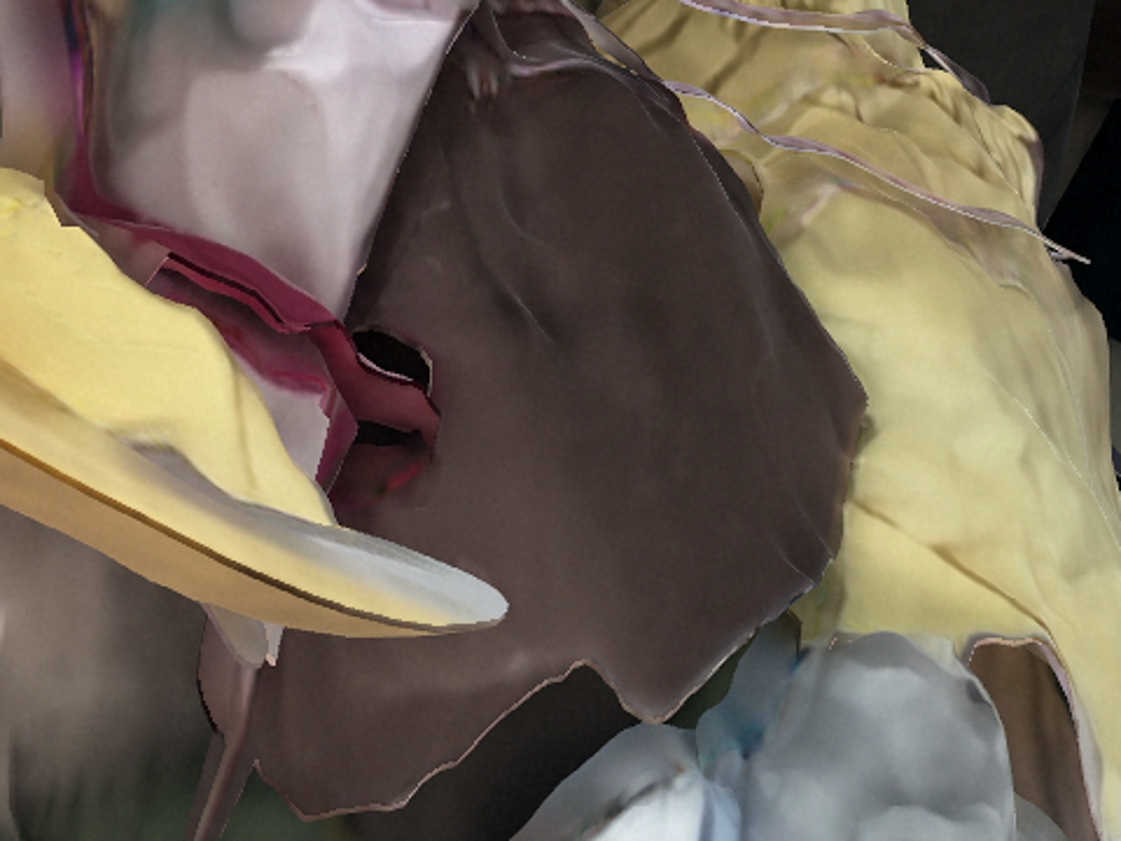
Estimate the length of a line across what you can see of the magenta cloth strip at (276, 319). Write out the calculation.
Physical size: about 9.3 cm
Endpoints: (115, 219), (438, 421)
Size in pixels = sqrt((438 - 115)^2 + (421 - 219)^2) = 381 px
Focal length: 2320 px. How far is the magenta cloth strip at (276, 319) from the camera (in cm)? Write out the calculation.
Depth = focal length * physical size / size in pixels = 2320 * 9.3 / 381 = 56.6 cm
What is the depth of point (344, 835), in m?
0.59
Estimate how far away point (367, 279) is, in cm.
59.6
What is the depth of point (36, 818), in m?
0.54
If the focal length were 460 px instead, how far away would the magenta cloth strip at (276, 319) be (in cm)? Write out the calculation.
Depth = focal length * physical size / size in pixels = 460 * 9.3 / 381 = 11.2 cm
